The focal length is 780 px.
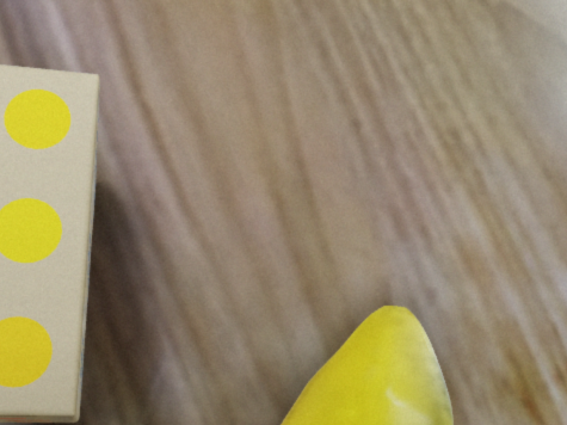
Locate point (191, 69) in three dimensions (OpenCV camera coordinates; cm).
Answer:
(-2.3, -3.6, 19.6)

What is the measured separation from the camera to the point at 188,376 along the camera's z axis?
6.90 inches

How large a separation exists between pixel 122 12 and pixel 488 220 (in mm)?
108

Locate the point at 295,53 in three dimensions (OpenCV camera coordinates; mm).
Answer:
(3, -42, 204)

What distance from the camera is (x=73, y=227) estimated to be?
0.399 feet

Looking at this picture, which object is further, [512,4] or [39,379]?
[512,4]

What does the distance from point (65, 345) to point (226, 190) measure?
0.079 m

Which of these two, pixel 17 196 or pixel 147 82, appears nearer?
pixel 17 196

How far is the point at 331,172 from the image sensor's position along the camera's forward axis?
0.197 meters

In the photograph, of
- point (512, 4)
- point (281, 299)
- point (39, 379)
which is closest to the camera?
point (39, 379)

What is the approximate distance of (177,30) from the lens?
198 mm

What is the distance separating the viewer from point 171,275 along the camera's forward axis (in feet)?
0.592

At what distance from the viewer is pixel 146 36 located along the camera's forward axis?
0.195 meters

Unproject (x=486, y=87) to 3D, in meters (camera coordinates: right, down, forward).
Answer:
(0.056, -0.034, 0.216)

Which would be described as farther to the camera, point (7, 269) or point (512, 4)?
point (512, 4)

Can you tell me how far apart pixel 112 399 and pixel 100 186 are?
1.92 inches

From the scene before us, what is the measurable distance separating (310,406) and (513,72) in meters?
0.116

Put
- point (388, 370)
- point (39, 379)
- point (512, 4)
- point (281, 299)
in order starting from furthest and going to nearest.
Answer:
point (512, 4)
point (281, 299)
point (388, 370)
point (39, 379)

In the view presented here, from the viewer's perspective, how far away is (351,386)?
6.06 inches

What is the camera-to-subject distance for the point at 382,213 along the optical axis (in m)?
0.198

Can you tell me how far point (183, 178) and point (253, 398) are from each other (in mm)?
54

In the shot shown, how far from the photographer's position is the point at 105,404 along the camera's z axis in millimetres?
169

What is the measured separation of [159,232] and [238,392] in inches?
1.62
